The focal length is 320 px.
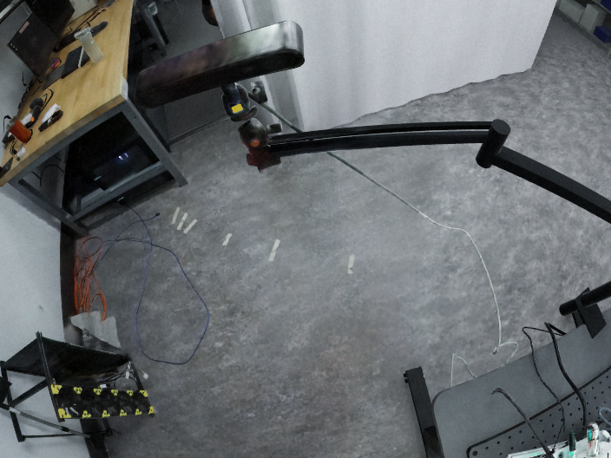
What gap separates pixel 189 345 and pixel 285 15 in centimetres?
158.7

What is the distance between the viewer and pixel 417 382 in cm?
117.2

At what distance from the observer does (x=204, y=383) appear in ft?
4.455

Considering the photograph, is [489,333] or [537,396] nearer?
[537,396]

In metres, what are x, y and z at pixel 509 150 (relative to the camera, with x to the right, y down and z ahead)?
(0.267, -0.103, 0.352)

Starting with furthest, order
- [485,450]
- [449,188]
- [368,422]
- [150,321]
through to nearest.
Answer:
[449,188] → [150,321] → [368,422] → [485,450]

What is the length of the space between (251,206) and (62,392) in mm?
1323

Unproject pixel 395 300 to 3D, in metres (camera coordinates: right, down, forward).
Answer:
(0.419, 0.335, 1.429)

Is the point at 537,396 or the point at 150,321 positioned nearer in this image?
the point at 537,396

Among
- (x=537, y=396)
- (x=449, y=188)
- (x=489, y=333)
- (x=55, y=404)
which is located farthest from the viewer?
(x=449, y=188)

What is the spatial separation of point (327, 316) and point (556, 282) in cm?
124.8

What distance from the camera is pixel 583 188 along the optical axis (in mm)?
317

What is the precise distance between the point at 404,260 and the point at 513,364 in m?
1.018

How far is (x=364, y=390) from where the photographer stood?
1269 mm

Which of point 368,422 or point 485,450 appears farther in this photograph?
point 368,422

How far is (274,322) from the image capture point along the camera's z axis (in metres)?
1.457

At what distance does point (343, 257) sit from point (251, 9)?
4.028 ft

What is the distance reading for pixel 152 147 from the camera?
5.029 feet

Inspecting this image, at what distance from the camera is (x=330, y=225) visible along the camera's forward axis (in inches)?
64.53

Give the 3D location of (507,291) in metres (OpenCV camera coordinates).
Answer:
(1.005, 0.317, 1.356)

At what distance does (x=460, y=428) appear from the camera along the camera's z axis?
0.468 metres

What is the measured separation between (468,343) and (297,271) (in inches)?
35.43

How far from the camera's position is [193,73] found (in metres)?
0.242
